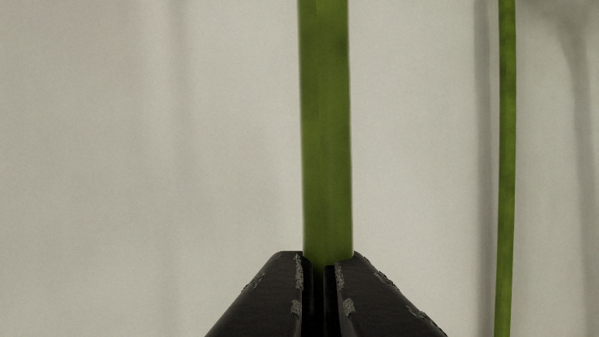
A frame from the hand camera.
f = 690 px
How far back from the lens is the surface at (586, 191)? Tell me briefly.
22.5 centimetres or so.
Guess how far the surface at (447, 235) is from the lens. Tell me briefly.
Roughly 20.8 centimetres from the viewpoint.
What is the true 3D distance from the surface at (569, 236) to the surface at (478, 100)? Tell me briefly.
5.2 centimetres or so.
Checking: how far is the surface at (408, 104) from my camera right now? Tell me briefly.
About 21.8 centimetres from the camera.
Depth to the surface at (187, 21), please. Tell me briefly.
Around 20.7 centimetres.
